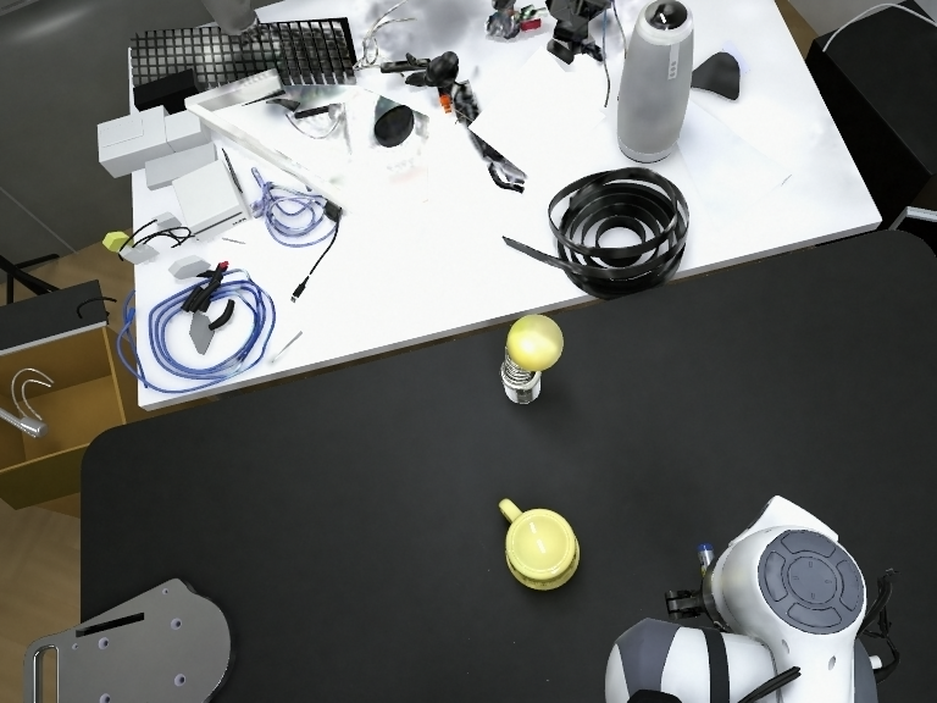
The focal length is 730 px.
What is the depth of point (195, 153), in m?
1.320
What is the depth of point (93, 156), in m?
1.922
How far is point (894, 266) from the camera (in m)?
1.058
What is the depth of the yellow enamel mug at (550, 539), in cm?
89.7
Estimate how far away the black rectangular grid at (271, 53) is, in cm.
143.4
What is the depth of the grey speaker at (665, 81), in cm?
106.4
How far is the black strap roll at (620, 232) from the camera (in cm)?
114.6
